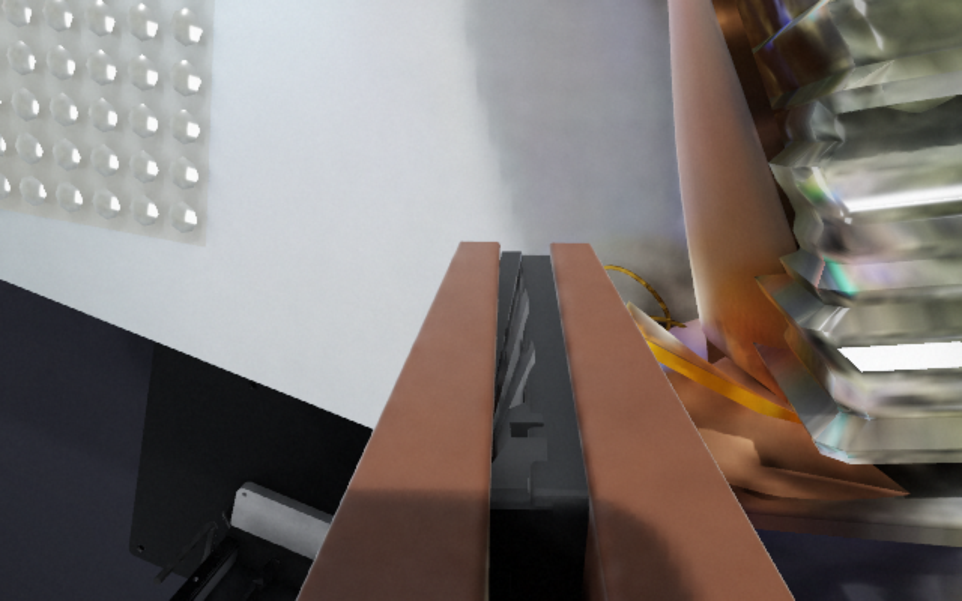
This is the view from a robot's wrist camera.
[request] Tell me whether the yellow rubber bands is left or right of the end effector. Tell me briefly.
[reply] Right, I think.
[request] Give the lateral move that would center the gripper on point (825, 188). Tell me briefly.
[reply] Just about 54 millimeters right.
[request] If the hand keeps moving straight where it points, how far until the fingertips are level with the yellow rubber bands? Tell me briefly.
[reply] The yellow rubber bands: 156 millimeters.
[request] Looking down from my wrist, is point (862, 140) off to my left? Answer yes or no.
[reply] No.
[request] which way to nudge the arm for point (767, 250), left or right
Tell me briefly.
[reply] Pretty sure it's right.
